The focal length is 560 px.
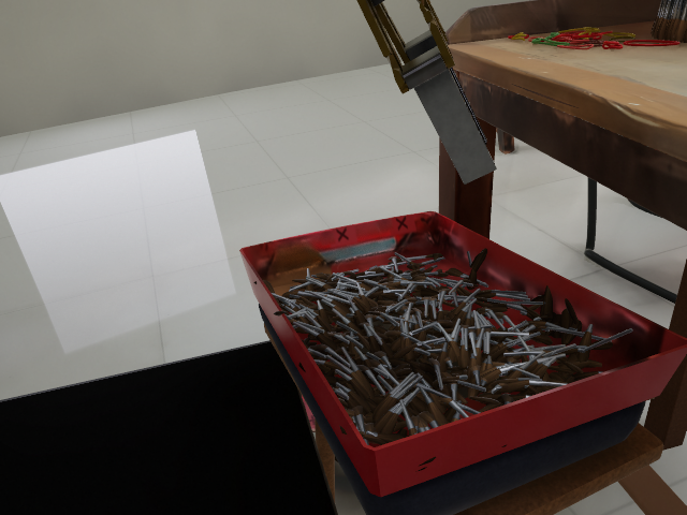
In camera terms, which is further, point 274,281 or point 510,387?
point 274,281

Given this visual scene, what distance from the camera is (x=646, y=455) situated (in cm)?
42.1

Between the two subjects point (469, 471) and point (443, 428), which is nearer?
point (443, 428)

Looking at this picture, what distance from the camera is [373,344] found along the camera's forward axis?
452 millimetres

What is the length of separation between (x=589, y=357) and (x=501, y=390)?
0.097m

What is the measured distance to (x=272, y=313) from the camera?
0.492m

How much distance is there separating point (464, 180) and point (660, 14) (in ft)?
1.248

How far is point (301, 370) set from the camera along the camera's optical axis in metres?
0.437

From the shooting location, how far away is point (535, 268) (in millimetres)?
502

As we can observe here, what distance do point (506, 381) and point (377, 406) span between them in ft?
0.311

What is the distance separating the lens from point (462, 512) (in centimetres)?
38.6

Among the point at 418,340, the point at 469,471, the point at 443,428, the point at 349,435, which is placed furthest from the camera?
the point at 418,340

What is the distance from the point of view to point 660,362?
367 mm

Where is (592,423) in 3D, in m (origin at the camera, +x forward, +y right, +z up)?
(0.386, 0.171, -0.114)

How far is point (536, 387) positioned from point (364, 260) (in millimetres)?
266

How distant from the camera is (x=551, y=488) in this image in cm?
39.8

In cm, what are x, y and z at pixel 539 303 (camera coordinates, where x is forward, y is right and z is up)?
(49.0, 17.1, -4.0)

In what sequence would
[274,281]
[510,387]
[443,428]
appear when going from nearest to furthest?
[443,428]
[510,387]
[274,281]

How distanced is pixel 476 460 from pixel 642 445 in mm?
164

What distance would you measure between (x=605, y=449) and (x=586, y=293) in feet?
0.391

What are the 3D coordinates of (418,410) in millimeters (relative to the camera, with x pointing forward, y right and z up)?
(383, 51, -105)

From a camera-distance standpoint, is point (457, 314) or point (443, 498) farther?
point (457, 314)

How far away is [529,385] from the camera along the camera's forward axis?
15.37 inches
